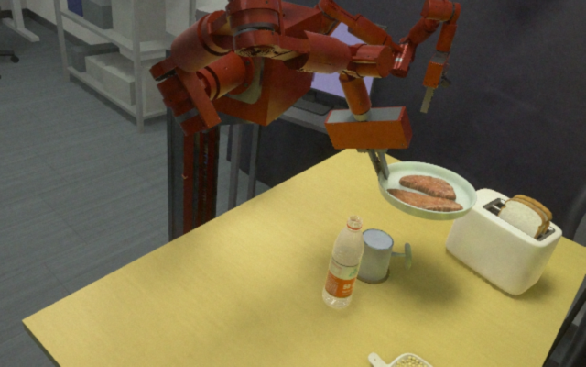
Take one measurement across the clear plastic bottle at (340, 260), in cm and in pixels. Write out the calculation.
Actual size: about 6.1 cm
Opposite edges: (330, 258), (359, 265)
Apparent size = sqrt((359 - 330)^2 + (265 - 258)^2) = 30 px
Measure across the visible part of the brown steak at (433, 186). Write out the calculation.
Actual size: about 11.9 cm
Opposite edges: (400, 178), (454, 192)
Apparent size = sqrt((454 - 400)^2 + (192 - 178)^2) = 56 px
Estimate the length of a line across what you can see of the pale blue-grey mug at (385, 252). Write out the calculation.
Actual size: about 10.1 cm
Opposite edges: (383, 276), (388, 234)
Apparent size = sqrt((388 - 383)^2 + (276 - 234)^2) = 42 px
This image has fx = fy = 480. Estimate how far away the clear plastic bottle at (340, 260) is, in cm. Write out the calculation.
Depth = focal length * actual size / apparent size = 480 * 6.1 / 30 = 97.6 cm
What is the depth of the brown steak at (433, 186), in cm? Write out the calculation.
Depth = focal length * actual size / apparent size = 480 * 11.9 / 56 = 102.0 cm
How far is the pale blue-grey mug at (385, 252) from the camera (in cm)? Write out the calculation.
Depth = focal length * actual size / apparent size = 480 * 10.1 / 42 = 115.4 cm
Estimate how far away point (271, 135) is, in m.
2.62
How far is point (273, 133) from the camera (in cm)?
260.2
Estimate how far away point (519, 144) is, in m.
1.72
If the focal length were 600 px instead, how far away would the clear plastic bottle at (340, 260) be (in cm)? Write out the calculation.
Depth = focal length * actual size / apparent size = 600 * 6.1 / 30 = 122.0 cm
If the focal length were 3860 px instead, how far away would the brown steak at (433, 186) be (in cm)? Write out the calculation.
Depth = focal length * actual size / apparent size = 3860 * 11.9 / 56 = 820.2 cm
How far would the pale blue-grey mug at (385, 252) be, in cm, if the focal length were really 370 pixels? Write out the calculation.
Depth = focal length * actual size / apparent size = 370 * 10.1 / 42 = 89.0 cm
